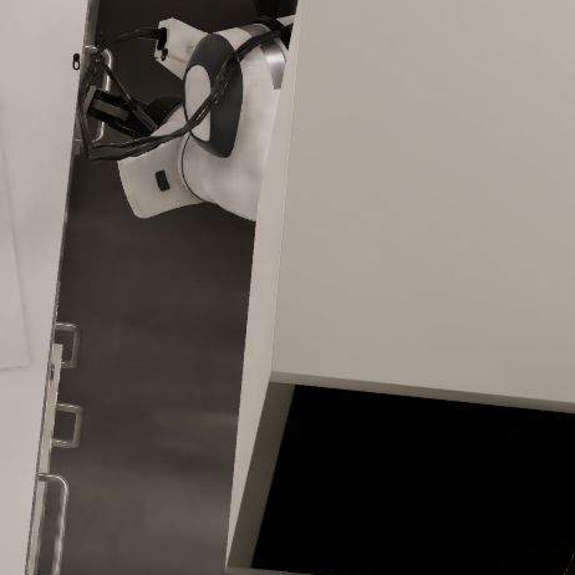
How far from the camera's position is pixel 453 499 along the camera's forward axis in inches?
110.99

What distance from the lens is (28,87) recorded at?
3720 mm

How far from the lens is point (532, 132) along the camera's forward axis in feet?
8.864

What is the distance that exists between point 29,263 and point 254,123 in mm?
261

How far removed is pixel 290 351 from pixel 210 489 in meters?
1.882

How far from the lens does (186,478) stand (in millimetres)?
4497

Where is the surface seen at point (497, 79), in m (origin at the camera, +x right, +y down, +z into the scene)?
(0.144, -0.143, 2.715)

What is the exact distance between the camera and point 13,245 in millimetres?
3654

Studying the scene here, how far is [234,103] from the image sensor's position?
3555mm

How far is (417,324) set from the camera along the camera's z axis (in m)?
2.640

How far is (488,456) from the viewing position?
2.734 m

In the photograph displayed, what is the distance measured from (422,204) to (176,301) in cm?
191.9

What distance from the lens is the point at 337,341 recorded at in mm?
2630

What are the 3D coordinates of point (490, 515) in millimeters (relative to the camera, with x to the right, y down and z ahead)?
(146, 164, 2844)

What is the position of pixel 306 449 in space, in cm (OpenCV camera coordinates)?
(1.3, 11.3, 275.1)

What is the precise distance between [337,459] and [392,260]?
17.9 centimetres
